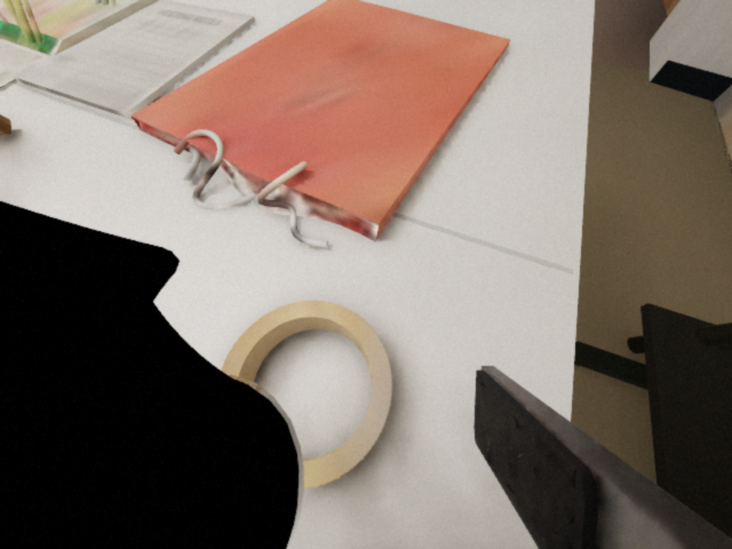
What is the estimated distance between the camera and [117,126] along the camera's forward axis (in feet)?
0.999

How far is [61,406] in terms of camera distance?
0.55 inches

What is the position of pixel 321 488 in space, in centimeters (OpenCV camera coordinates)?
(-2.4, 11.8, 15.4)

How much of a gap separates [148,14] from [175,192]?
1.264 feet

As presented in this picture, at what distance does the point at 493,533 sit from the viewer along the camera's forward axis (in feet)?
0.478

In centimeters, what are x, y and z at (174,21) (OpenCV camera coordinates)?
(-28.0, -37.0, 41.0)

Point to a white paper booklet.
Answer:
[133,57]

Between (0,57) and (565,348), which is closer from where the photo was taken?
(565,348)

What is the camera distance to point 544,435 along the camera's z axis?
0.055 meters

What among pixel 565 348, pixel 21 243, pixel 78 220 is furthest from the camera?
pixel 78 220

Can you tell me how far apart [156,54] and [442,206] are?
0.424m

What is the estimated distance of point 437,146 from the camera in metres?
0.285

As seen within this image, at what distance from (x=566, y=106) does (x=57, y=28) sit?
682 millimetres

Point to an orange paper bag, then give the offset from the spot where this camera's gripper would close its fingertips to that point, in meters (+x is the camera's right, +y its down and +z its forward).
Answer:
(378,108), offset (0.022, -0.219, 0.209)

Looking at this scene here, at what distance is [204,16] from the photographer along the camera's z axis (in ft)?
1.371

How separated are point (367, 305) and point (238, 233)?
12.7 centimetres

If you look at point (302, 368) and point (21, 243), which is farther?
point (302, 368)

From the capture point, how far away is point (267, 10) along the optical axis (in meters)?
0.444

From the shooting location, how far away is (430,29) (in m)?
0.395
